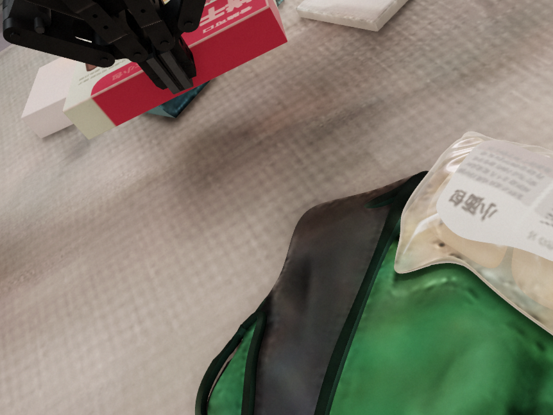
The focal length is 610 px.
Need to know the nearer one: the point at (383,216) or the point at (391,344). The point at (391,344).
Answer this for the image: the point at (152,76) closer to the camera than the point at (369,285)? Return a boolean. False
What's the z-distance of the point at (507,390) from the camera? Approximately 25.7 cm.
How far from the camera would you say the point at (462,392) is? Approximately 25.8 cm.
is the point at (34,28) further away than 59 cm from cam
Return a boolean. False
